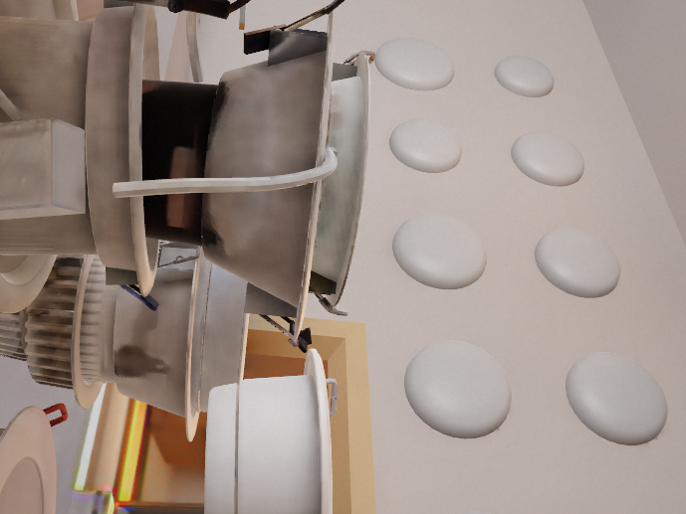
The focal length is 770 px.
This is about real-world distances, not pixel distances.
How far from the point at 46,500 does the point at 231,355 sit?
14.3 cm

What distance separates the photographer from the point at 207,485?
0.760ft

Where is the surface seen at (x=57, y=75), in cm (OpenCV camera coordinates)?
(-13.2, -8.4, 35.8)

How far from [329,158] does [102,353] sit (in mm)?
288

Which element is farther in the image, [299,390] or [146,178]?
[146,178]

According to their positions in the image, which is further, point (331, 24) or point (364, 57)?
point (364, 57)

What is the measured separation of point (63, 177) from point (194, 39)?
0.701 ft

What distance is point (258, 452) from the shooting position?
23.4 cm

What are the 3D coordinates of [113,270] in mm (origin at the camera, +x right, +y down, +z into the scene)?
(-122, 7, 411)

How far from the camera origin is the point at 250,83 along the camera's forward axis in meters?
0.382

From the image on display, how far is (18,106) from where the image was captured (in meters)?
0.352

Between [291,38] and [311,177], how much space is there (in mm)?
99

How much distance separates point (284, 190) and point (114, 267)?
0.111 meters

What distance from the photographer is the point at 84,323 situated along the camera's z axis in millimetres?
543

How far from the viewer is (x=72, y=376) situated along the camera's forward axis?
532mm

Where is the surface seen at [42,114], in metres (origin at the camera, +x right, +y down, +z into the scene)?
(-0.137, -0.065, 0.353)

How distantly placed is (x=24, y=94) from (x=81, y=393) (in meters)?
0.269

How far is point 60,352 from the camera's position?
543mm

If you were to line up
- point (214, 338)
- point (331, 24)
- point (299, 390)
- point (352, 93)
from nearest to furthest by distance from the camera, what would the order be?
point (299, 390)
point (331, 24)
point (352, 93)
point (214, 338)

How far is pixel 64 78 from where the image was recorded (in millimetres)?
358

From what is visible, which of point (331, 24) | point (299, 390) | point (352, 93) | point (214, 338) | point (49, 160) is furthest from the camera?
point (214, 338)

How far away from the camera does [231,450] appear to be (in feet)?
0.770

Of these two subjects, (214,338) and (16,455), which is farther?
(214,338)
